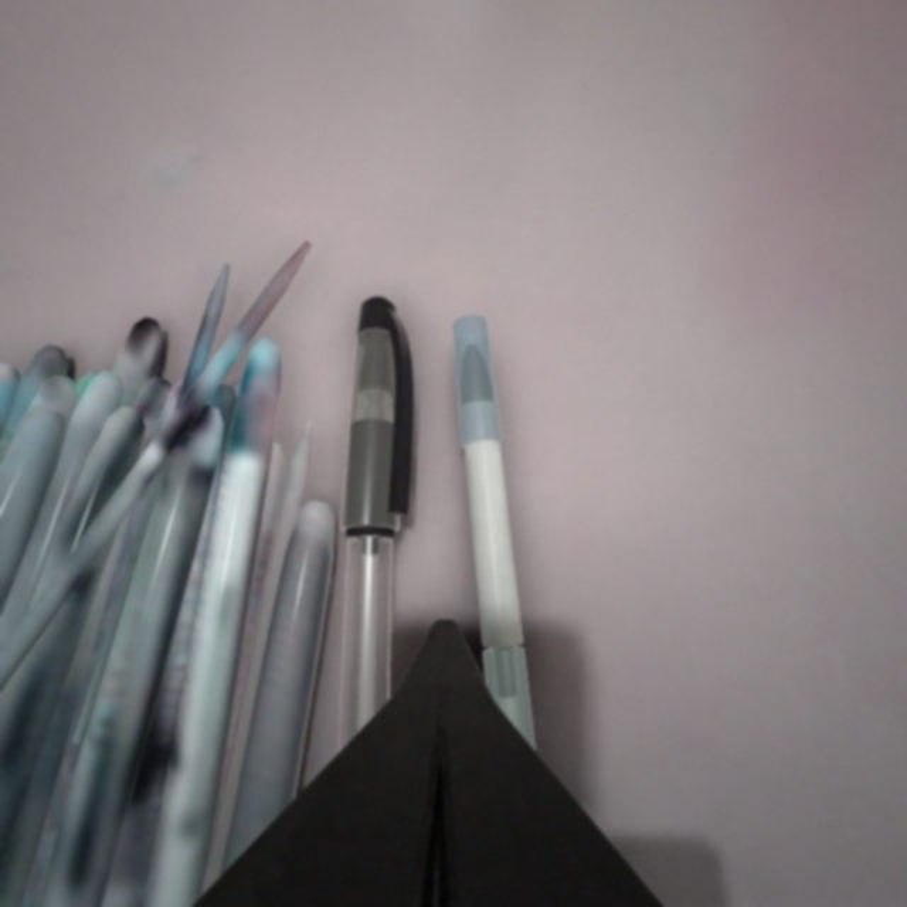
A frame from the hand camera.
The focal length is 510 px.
Sideways distance, fingertips to the pen barrel at (488, 479)? Reply in plain English.
Answer:
That's 0.010 meters to the right.
Right or left: which way to slide the gripper toward the pen at (248, 493)? Reply in plain English.
Answer:
Left, no doubt.
tell me up or down in the wrist image to point at the pen at (248, 493)
Reply in plain English.
Answer:
Shift up, then it points at the pen at (248, 493).
Is the surface at (418, 583) or the surface at (122, 169) nearer my end effector? Reply in plain English.
Answer:
the surface at (418, 583)
